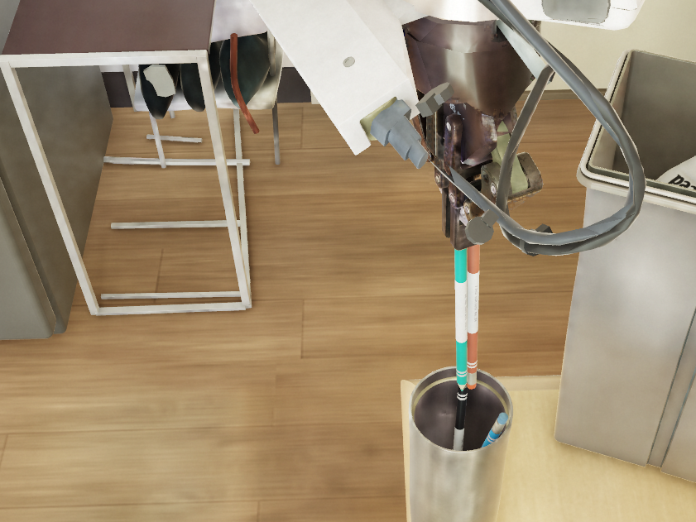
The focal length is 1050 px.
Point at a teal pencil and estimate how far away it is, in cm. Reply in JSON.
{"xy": [461, 325], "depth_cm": 70.4}
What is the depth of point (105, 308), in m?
2.108
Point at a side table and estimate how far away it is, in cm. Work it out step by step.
Location: (127, 2)
Endpoints: (28, 143), (220, 124)
Size in the image = √((220 − 28)² + (143 − 124)²) = 193 px
True size ≈ 32.6 cm
Distance = focal length × true size ÷ size in the image = 1050 × 32.6 ÷ 193 = 177.4 cm
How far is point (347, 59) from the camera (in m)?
0.468
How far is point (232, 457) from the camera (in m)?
1.883
